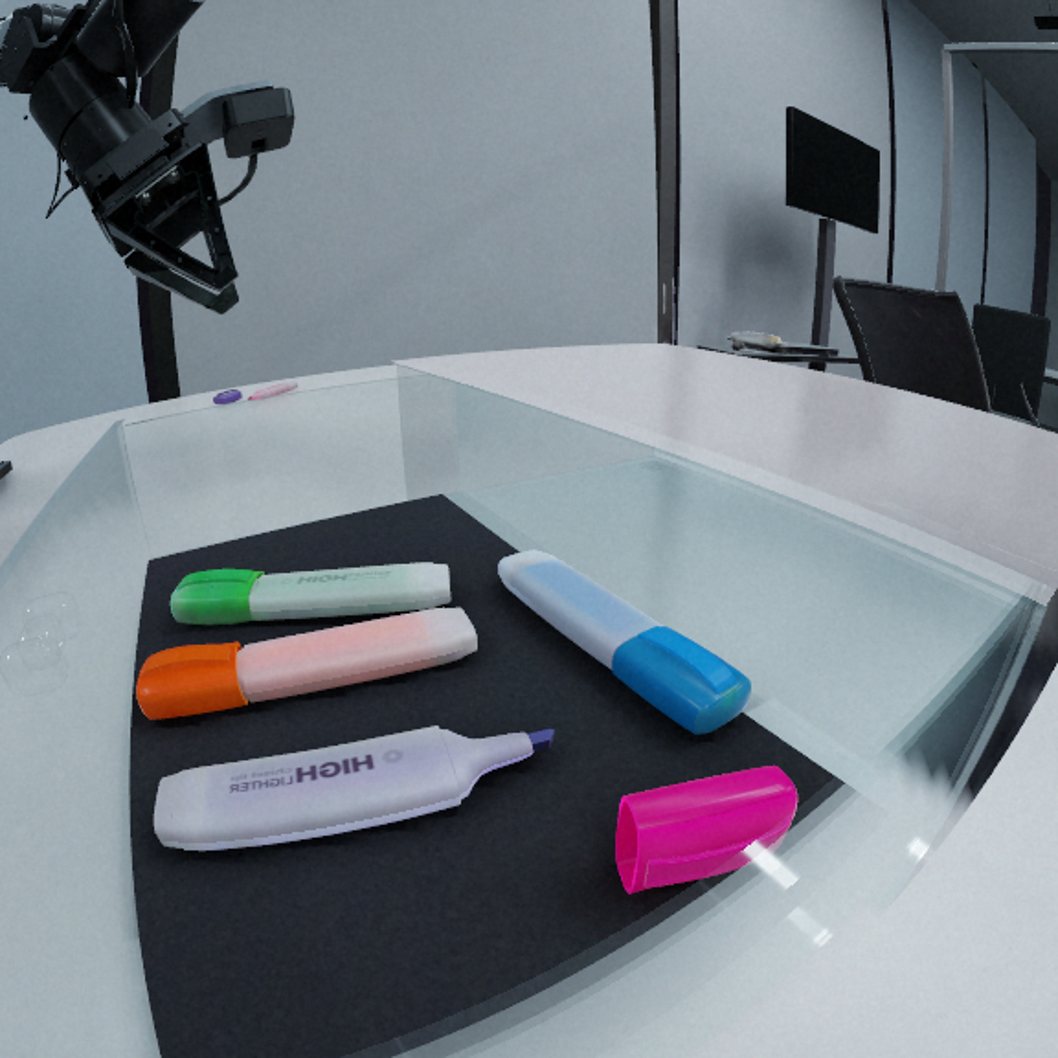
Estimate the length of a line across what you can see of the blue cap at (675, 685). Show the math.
Real span: about 2.3 cm
Edges: (659, 710), (702, 646)
Span in the image = sqrt((702 - 659)^2 + (710 - 646)^2) = 77 px
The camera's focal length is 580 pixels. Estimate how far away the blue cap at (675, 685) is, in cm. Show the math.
Depth = focal length * real span / span in the image = 580 * 2.3 / 77 = 17.3 cm
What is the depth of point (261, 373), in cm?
124.6
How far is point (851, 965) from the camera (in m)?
0.096
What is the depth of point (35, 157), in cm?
72.4
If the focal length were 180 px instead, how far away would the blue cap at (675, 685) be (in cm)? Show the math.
Depth = focal length * real span / span in the image = 180 * 2.3 / 77 = 5.4 cm
